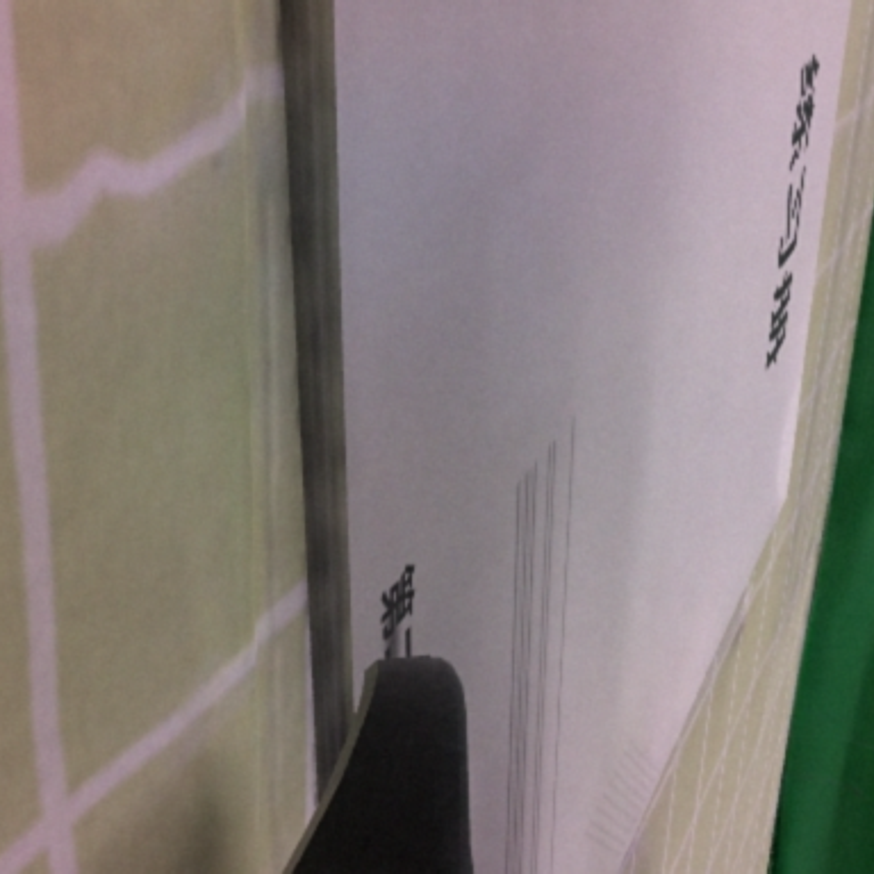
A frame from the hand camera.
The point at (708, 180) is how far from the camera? It's roughly 241 millimeters from the lens.
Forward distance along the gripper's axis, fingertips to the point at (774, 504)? The point at (774, 504) is 258 millimeters ahead.
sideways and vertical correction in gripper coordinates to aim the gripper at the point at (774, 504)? You'd move 95 millimeters right and 99 millimeters down.
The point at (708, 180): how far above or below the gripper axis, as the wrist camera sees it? Around 20 millimeters up, I think.
